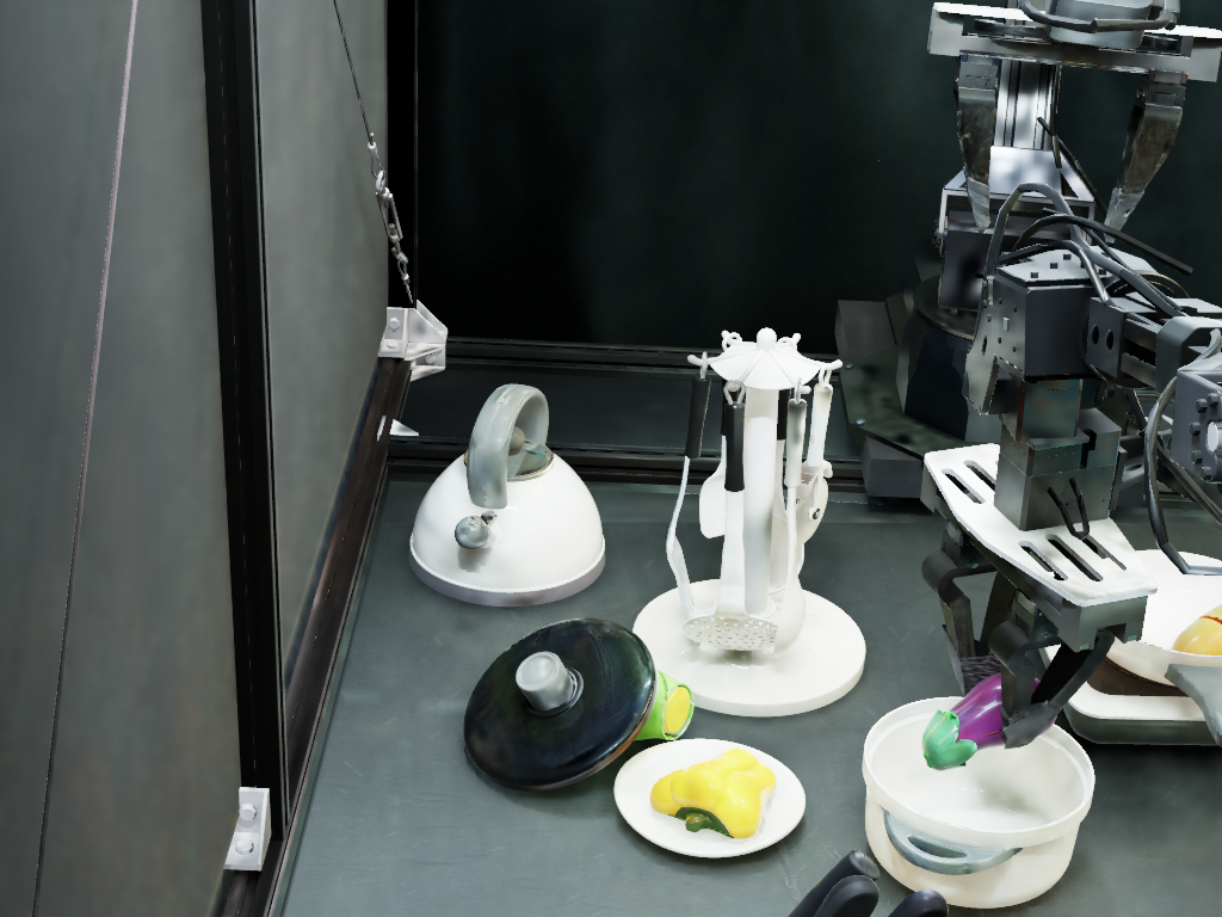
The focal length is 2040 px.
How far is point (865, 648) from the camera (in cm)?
121.1
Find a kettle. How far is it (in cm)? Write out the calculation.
Location: (467, 506)
Opposite edges: (409, 551), (574, 472)
Size in pixels = sqrt((574 - 409)**2 + (551 - 472)**2) = 183 px
Real size ~ 11.6 cm
Depth = focal length * real size / size in pixels = 2040 * 11.6 / 183 = 129.3 cm
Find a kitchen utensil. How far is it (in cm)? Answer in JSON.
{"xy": [734, 472], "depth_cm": 110.9}
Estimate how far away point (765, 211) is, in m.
1.547
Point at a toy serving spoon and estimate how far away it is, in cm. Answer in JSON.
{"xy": [791, 621], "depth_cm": 114.1}
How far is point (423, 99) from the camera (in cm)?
148.6
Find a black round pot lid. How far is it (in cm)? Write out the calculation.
Location: (579, 719)
Opposite edges: (473, 762), (646, 646)
Size in pixels = sqrt((646 - 473)**2 + (762 - 646)**2) = 208 px
Real size ~ 11.2 cm
Depth = focal length * real size / size in pixels = 2040 * 11.2 / 208 = 109.8 cm
